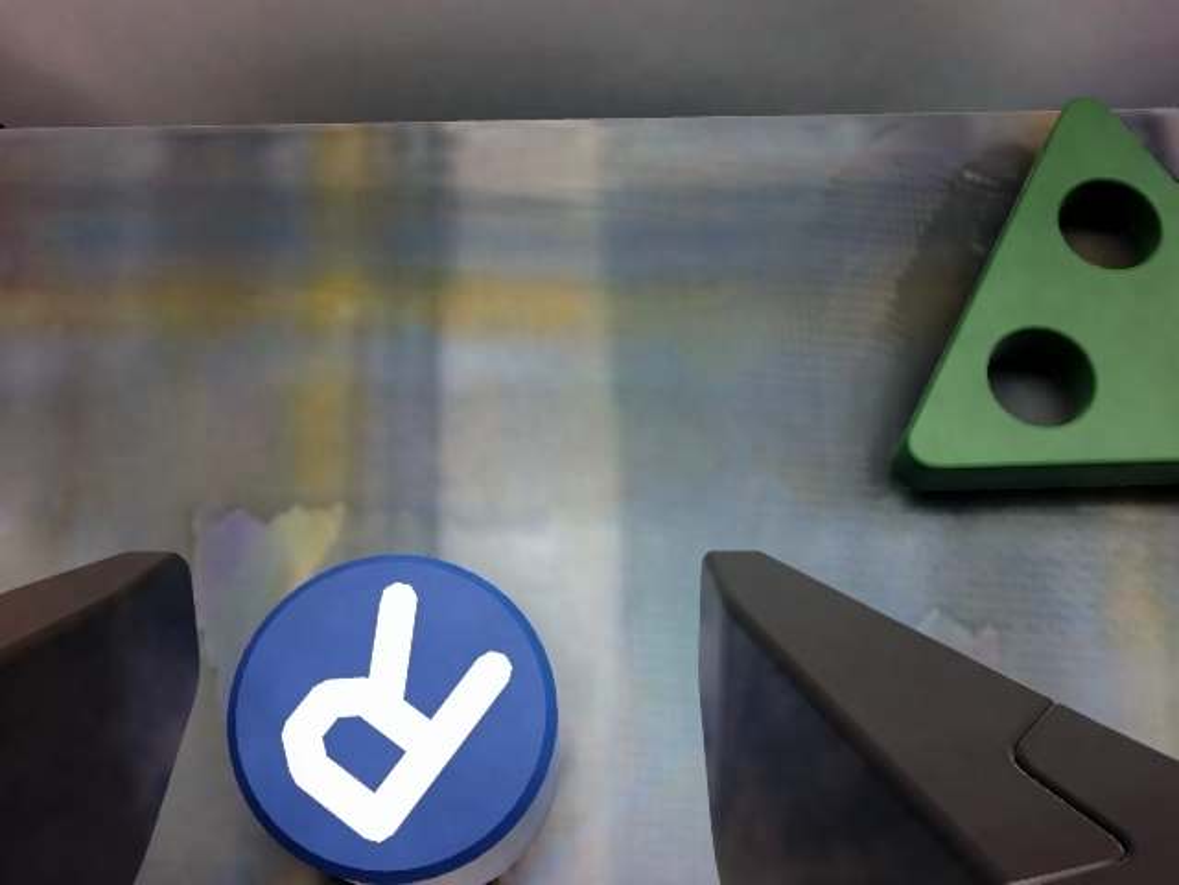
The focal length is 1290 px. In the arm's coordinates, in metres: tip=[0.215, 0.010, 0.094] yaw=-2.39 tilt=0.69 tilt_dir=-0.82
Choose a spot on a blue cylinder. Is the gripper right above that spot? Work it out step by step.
Blue cylinder: pixel (373, 688)
Going straight down, the gripper lands at: (470, 677)
Gap right in the image ≈ -0.009 m
Gap up in the image ≈ -0.001 m
Image right, in the arm's axes = (cos(yaw), sin(yaw)) = (cos(-2.39), sin(-2.39)) = (-0.731, -0.683)
Image up, in the arm's axes = (-sin(yaw), cos(yaw)) = (0.683, -0.731)
Move = gap right * image right + gap up * image up = -0.009 * (-0.731, -0.683) + (-0.001) * (0.683, -0.731) = (0.006, 0.007) m
Goal = tip + move = (0.215, 0.010) + (0.006, 0.007) = (0.221, 0.017) m
Length of the move = sqrt(0.006^2 + 0.007^2) = 0.009 m
Lined up (within 0.02 m)? 0.009 < 0.02, so yes
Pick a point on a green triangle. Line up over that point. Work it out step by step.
Green triangle: pixel (955, 419)
Going straight down, the gripper lands at: (470, 677)
Gap right in the image ≈ 0.050 m
Gap up in the image ≈ 0.033 m
Image right, in the arm's axes = (cos(yaw), sin(yaw)) = (cos(-2.39), sin(-2.39)) = (-0.731, -0.683)
Image up, in the arm's axes = (-sin(yaw), cos(yaw)) = (0.683, -0.731)
Move = gap right * image right + gap up * image up = 0.050 * (-0.731, -0.683) + 0.033 * (0.683, -0.731) = (-0.014, -0.058) m
Goal = tip + move = (0.215, 0.010) + (-0.014, -0.058) = (0.201, -0.048) m
Length of the move = sqrt((-0.014)^2 + (-0.058)^2) = 0.060 m
Already lined up (within 0.02 m)? 0.060 >= 0.02, so no
